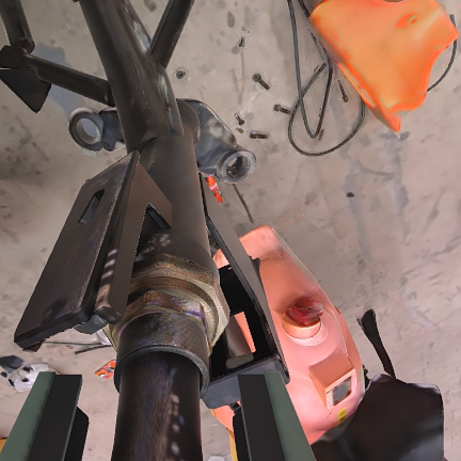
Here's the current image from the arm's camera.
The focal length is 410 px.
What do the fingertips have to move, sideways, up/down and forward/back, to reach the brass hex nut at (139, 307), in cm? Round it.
1 cm left / 2 cm up / 2 cm forward
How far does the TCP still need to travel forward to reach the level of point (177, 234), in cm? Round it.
5 cm
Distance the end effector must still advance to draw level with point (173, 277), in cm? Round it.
3 cm
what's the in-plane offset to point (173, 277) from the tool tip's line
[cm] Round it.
0 cm right / 2 cm up
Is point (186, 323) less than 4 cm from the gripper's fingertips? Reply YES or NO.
YES
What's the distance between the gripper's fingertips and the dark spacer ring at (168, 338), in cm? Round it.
2 cm
